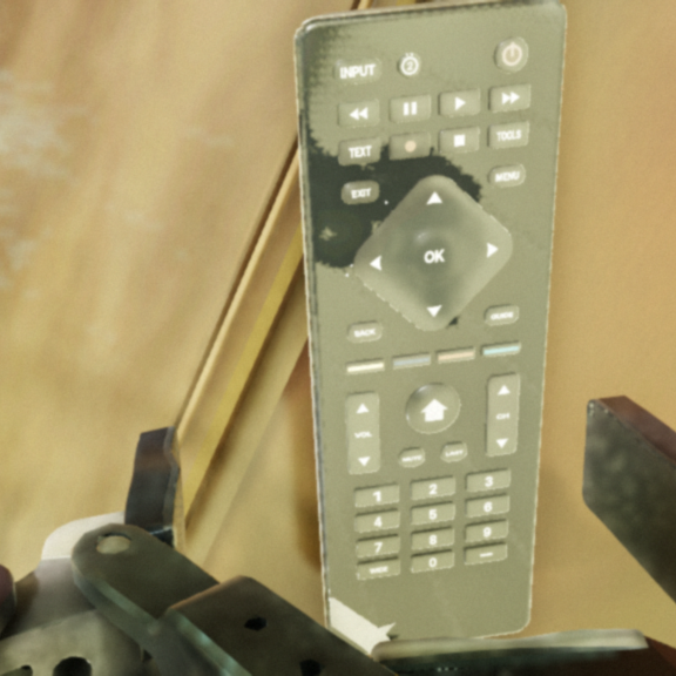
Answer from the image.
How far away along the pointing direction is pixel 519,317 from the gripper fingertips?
3.2 cm.
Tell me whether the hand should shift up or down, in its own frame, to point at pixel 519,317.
Up.
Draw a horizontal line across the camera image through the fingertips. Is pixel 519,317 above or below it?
Above.
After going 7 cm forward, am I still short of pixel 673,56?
No.
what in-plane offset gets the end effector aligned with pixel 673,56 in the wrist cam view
Right 8.0 cm, up 7.2 cm.
